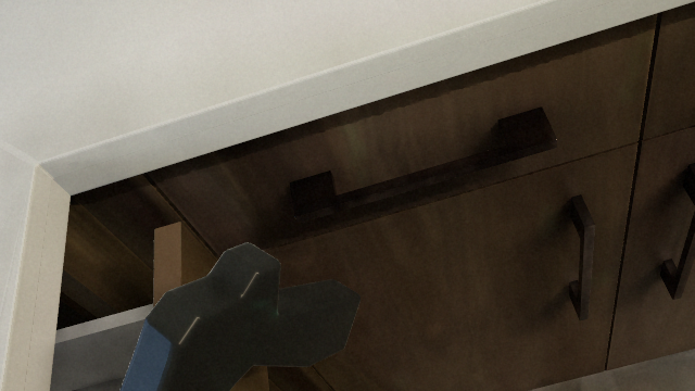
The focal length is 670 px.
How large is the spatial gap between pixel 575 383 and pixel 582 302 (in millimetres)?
457

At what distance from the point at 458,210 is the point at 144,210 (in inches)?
10.50

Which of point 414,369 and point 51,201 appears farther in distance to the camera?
point 414,369

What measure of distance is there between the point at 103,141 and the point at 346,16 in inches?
6.94

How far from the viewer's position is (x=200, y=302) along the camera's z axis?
28.7cm

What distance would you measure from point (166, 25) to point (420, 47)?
19.2 cm

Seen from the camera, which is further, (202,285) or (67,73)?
(67,73)

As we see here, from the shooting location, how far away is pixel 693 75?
1.633 ft

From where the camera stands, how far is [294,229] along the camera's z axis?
0.573m

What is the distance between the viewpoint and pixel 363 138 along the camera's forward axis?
0.493m

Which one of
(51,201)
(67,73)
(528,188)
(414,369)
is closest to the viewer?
(51,201)

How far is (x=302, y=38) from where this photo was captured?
432mm

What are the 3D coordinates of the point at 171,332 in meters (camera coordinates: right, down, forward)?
(-0.073, 0.057, 0.276)

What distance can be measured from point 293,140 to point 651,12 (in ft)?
0.818

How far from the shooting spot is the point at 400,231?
23.76 inches

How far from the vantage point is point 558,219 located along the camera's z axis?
632 mm

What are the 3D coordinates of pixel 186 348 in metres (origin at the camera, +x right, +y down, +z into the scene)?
(-0.067, 0.063, 0.276)

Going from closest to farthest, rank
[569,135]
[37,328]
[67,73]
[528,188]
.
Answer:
1. [37,328]
2. [67,73]
3. [569,135]
4. [528,188]

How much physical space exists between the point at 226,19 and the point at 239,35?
0.023 m

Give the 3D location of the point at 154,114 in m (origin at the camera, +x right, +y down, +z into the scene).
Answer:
(-0.124, -0.052, 0.429)

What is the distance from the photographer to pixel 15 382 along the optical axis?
0.353 m

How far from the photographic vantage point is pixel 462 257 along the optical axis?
0.660m

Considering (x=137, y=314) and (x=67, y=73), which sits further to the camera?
(x=67, y=73)
